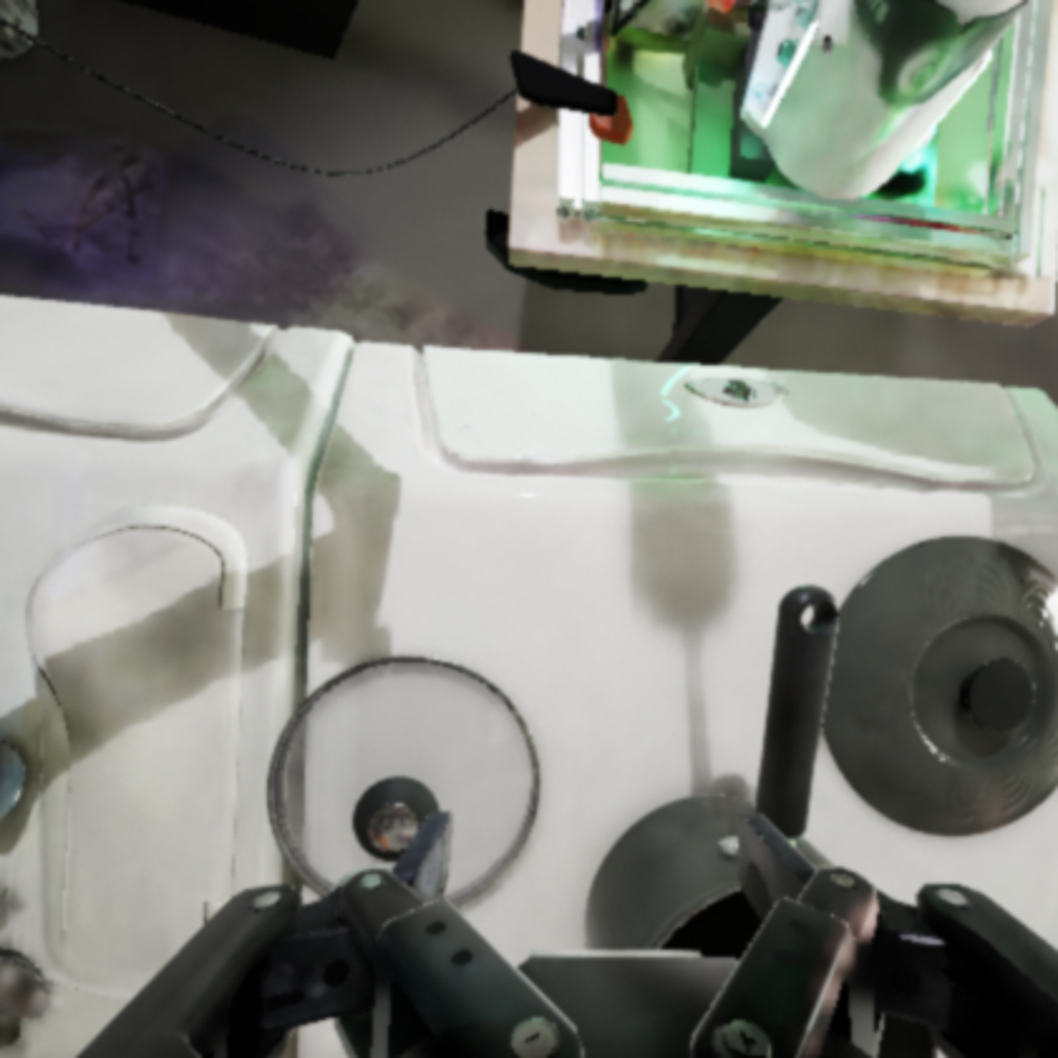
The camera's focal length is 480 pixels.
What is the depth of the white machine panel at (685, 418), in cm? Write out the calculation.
True size ~ 53.3 cm
Edge pixels: (430, 402), (1024, 441)
Size in the image = sqrt((1024 - 430)**2 + (441 - 402)**2) = 595 px
Distance from the camera = focal length * true size / size in the image = 480 * 53.3 / 595 = 43.0 cm
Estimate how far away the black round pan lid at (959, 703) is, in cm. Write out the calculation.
True size ~ 24.4 cm
Edge pixels: (940, 836), (985, 536)
Size in the image = sqrt((985 - 940)**2 + (836 - 536)**2) = 303 px
Distance from the camera = focal length * true size / size in the image = 480 * 24.4 / 303 = 38.7 cm
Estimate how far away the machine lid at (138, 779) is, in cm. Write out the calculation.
True size ~ 30.2 cm
Edge pixels: (138, 526), (138, 969)
Size in the image = 969 - 526 = 443 px
Distance from the camera = focal length * true size / size in the image = 480 * 30.2 / 443 = 32.7 cm
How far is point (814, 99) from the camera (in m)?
0.397
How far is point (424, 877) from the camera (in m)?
0.116
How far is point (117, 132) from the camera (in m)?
1.150
